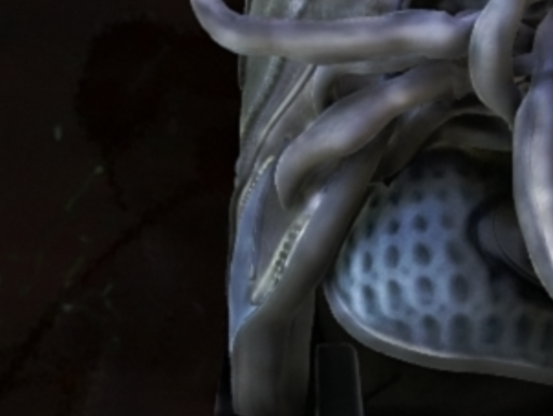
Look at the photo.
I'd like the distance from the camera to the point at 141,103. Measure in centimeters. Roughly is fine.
32cm
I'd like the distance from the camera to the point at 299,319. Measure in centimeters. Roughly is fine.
14cm
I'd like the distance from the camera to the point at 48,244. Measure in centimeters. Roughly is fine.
34cm
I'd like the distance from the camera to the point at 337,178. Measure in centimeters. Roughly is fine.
12cm
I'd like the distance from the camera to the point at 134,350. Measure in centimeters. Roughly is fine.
35cm
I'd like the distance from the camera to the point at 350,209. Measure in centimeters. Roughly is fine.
12cm
